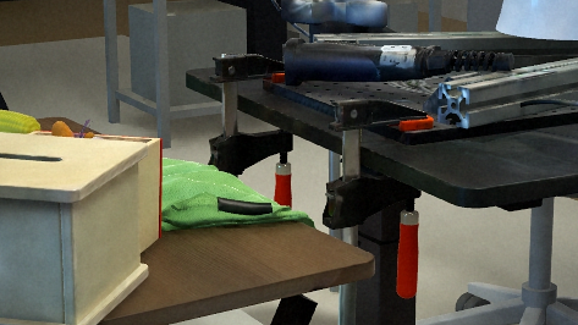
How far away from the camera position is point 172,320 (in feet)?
3.625

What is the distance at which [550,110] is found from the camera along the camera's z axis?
1.495 m

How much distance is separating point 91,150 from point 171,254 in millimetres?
146

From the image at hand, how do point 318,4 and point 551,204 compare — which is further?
point 551,204

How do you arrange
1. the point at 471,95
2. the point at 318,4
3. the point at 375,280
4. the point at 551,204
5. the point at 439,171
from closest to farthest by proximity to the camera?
the point at 439,171 < the point at 471,95 < the point at 375,280 < the point at 318,4 < the point at 551,204

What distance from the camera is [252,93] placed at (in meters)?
1.628

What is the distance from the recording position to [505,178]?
1.280 metres

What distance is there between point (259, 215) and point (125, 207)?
0.665ft

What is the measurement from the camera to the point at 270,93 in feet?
5.344

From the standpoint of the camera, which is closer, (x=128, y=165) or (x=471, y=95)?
(x=128, y=165)

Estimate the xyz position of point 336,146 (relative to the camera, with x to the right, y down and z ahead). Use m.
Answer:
(0.047, -0.016, 1.436)

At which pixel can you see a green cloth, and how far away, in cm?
(192,185), 137.7 cm

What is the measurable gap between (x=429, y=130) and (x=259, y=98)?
26.2 cm

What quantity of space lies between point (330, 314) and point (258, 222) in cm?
177.3

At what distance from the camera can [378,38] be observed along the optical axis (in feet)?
5.512

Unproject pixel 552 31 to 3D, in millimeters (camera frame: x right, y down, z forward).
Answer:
(286, -142, 1575)

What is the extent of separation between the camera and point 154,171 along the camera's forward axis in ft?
4.039

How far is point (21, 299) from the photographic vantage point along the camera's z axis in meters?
1.042
